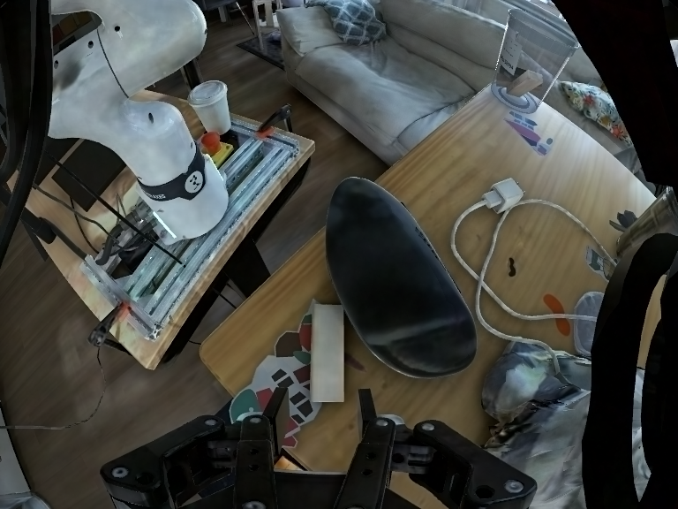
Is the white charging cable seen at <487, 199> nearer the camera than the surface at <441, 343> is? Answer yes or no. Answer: no
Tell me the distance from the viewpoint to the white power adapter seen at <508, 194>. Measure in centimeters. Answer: 27.7
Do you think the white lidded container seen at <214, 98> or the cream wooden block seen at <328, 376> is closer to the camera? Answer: cream wooden block
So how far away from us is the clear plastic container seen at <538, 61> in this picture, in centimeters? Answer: 29.2
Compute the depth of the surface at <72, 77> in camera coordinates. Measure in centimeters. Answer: 20.5
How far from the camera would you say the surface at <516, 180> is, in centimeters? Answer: 31.9
